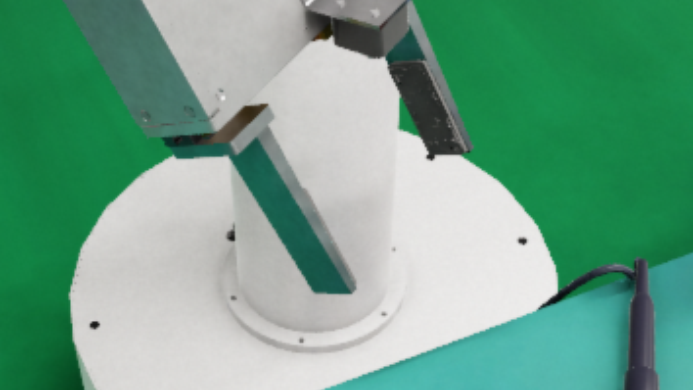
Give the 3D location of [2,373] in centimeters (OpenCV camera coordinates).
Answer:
(-42.7, 22.2, 162.6)

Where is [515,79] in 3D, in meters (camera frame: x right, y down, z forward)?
(0.260, -0.177, 2.036)

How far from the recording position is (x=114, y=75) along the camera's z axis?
51.0 centimetres

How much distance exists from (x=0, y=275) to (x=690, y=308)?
123.1cm

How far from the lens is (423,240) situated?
1.422 metres

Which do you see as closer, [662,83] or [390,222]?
[390,222]

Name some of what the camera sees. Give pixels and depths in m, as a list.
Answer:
- black soldering iron cord (582, 281): 0.697 m

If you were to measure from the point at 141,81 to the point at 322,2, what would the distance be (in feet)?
0.265

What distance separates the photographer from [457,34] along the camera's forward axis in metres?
2.114

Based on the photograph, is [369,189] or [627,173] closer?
[369,189]

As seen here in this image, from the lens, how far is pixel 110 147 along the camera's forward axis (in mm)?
1919

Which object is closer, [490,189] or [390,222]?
[390,222]

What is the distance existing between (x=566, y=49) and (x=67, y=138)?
786mm

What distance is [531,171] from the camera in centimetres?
189.1

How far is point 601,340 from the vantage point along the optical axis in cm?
67.5

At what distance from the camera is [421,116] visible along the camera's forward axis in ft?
2.049

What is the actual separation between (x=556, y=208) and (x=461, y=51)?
1.189 feet

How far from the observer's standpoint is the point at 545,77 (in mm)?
2039
